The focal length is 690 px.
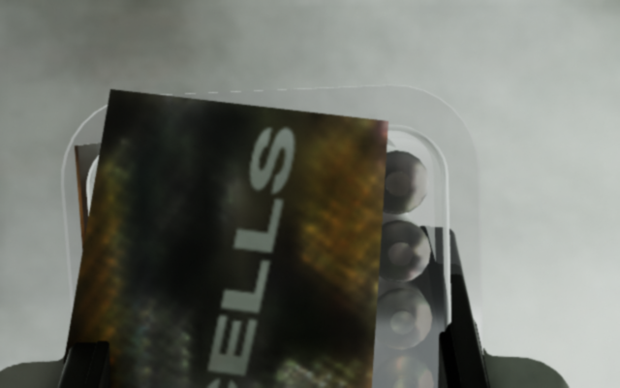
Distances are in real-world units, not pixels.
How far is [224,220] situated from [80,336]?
29mm

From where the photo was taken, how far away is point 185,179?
0.104 metres

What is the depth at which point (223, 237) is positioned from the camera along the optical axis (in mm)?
105

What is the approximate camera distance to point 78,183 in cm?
10.6

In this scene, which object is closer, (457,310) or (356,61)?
(457,310)

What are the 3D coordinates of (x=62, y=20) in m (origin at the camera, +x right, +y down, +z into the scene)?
(-0.067, -0.047, 0.187)

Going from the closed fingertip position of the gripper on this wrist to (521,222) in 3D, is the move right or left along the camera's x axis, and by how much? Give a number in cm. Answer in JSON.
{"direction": "right", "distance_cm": 6.6}

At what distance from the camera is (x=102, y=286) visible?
0.106 m

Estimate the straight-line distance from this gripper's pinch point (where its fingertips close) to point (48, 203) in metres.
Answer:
0.089

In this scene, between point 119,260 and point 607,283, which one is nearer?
point 119,260

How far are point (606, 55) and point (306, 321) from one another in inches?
5.15

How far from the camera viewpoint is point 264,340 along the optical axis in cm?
10.7

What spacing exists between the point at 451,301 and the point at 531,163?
0.094 metres

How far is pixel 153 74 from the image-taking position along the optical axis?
0.620 feet

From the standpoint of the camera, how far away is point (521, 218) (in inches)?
7.73

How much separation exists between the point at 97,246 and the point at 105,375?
0.020 m

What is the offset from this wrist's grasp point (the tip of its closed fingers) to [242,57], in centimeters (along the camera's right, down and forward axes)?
(-1.3, -4.8, 5.2)

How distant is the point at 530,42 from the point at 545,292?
71mm

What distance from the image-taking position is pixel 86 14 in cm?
18.6

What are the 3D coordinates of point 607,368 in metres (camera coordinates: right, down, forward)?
(0.088, 0.051, 0.203)

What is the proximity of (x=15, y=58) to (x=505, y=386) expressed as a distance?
153 millimetres

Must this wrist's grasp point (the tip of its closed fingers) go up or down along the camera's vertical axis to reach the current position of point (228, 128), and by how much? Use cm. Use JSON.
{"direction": "up", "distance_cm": 2.1}

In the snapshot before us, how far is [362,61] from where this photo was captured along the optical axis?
189 mm

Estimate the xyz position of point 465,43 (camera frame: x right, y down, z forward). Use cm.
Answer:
(4.3, -4.1, 18.9)

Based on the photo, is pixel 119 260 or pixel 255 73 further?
pixel 255 73
